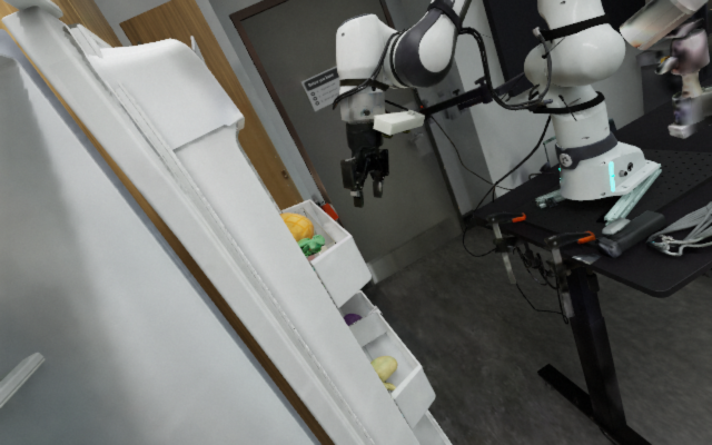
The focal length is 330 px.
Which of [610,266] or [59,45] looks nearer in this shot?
[59,45]

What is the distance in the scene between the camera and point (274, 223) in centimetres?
49.2

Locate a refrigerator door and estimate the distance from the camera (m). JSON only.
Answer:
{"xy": [159, 82], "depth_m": 0.403}

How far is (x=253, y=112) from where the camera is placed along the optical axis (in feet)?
5.639

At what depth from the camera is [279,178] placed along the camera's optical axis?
1841mm

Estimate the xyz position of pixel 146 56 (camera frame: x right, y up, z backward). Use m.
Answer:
(-0.245, 0.194, -0.391)

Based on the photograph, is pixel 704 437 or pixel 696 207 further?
pixel 704 437

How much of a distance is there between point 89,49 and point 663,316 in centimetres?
220.0

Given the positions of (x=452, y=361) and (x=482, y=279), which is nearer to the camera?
(x=452, y=361)

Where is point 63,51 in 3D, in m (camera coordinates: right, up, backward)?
(-0.298, 0.174, -0.341)

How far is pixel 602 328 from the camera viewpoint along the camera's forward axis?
101.0 centimetres

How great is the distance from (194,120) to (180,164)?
58 millimetres

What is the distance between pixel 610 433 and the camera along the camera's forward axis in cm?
118.8

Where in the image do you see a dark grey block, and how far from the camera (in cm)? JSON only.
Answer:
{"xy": [622, 229], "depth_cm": 73.9}

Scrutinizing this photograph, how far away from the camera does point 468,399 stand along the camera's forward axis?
5.287 feet

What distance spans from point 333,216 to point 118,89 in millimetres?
2074

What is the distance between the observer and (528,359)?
1660 mm

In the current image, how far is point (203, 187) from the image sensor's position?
0.448 meters

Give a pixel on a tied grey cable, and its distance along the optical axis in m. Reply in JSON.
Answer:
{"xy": [696, 217], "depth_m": 0.714}

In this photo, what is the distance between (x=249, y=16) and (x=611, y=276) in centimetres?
232.1
